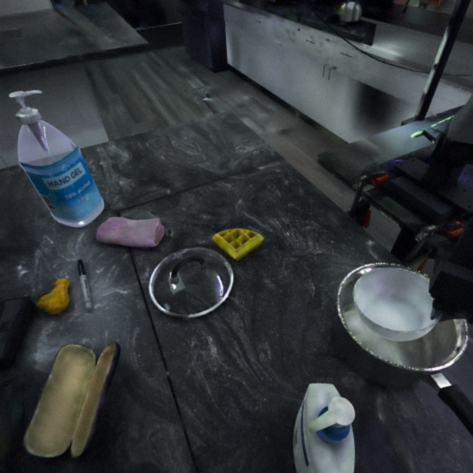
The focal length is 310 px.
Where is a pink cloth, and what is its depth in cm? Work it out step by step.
Location: (152, 231)
Endpoints: (96, 231), (163, 233)
Span in pixels = √((163 - 96)² + (233 - 231)²) = 67 px
Actual span ≈ 15.0 cm
Depth = focal length × actual span / span in pixels = 310 × 15.0 / 67 = 69.4 cm
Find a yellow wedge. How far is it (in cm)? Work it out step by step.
Location: (235, 240)
Endpoints: (231, 229), (248, 253)
Span in pixels = √((248 - 231)² + (253 - 229)²) = 29 px
Actual span ≈ 6.6 cm
Depth = focal length × actual span / span in pixels = 310 × 6.6 / 29 = 70.6 cm
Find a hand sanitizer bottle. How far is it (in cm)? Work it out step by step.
Location: (46, 173)
Endpoints: (28, 124), (90, 221)
Span in pixels = √((90 - 28)² + (221 - 124)²) = 115 px
Actual span ≈ 24.0 cm
Depth = focal length × actual span / span in pixels = 310 × 24.0 / 115 = 64.7 cm
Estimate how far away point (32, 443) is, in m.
0.423
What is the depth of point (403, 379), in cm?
44.2
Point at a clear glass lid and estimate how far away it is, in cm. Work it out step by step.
Location: (181, 284)
Endpoints: (150, 296), (231, 269)
Span in pixels = √((231 - 150)² + (296 - 269)²) = 85 px
Actual span ≈ 16.9 cm
Depth = focal length × actual span / span in pixels = 310 × 16.9 / 85 = 61.6 cm
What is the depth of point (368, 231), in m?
2.170
